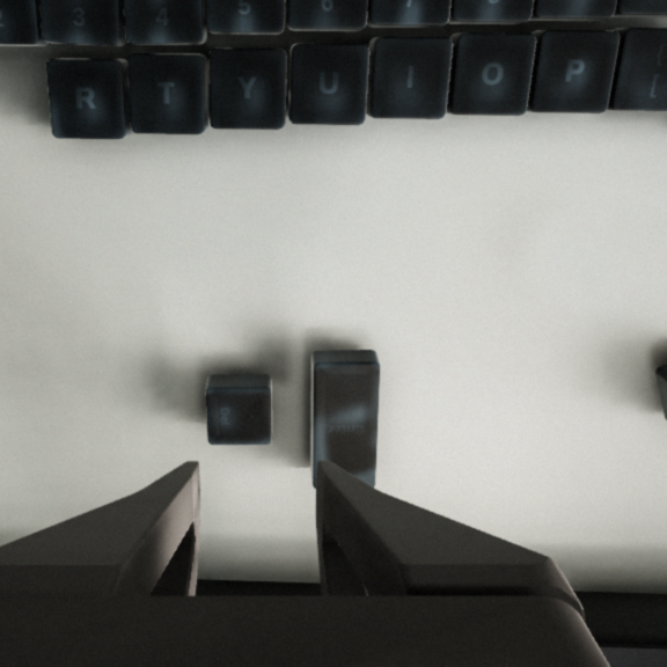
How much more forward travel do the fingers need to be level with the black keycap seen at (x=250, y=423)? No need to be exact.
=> 2 cm
